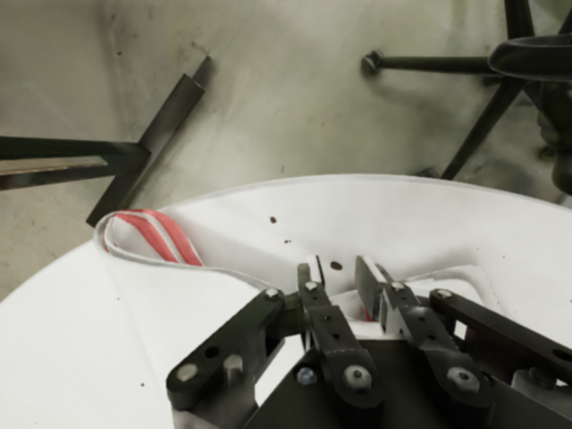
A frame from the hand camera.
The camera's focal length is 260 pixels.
[request] Camera-to-spot at [87, 328] range? Measure in centimeters. Answer in JSON.
[reply] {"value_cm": 21.3}
[request] Compute the depth of the office chair at [550, 70] in camera coordinates. Measure in centimeters. Answer in JSON.
[reply] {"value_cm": 33.2}
[request] The spot at [430, 182] vs the spot at [169, 48], which is nearer the lens? Answer in JSON.
[reply] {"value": "spot at [430, 182]"}
[request] Give me the depth of the spot at [207, 385]. Measure in centimeters. Answer in JSON.
[reply] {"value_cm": 7.4}
[request] Please report the distance between the lens and the spot at [411, 267]. Measure in centimeters. Answer in JSON.
[reply] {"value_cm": 19.1}
[request] From this vantage point, how far off is the spot at [281, 286]? Measure in centimeters. Answer in JSON.
[reply] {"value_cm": 19.8}
[request] How far is the spot at [414, 426] from me, looking through this camera? Measure in centimeters. Answer in JSON.
[reply] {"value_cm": 6.1}
[request] In three-dimensional space, how far apart are the spot at [411, 267] and the office chair at [550, 70]? Measure in centimeters. Answer in JSON.
[reply] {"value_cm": 36.0}
